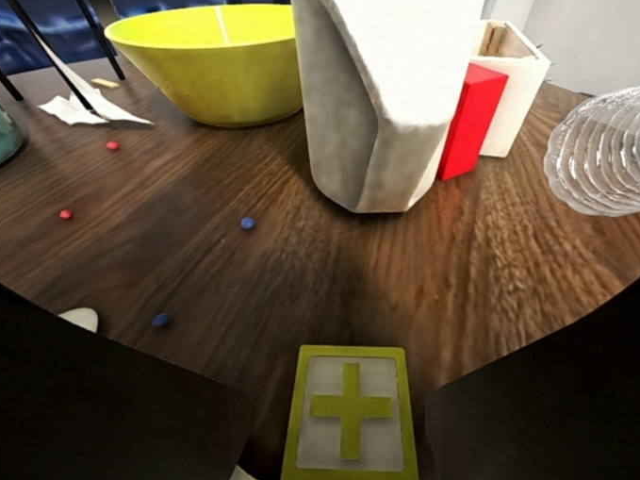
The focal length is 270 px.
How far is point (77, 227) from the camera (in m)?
0.15
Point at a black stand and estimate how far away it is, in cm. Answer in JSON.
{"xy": [26, 21], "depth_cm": 21.0}
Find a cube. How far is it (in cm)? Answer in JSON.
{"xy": [336, 431], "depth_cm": 6.3}
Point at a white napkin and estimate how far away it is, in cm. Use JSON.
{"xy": [73, 115], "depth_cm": 24.0}
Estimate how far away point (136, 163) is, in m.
0.20
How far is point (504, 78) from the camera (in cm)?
14.5
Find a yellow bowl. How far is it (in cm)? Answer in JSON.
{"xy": [252, 74], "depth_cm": 18.7}
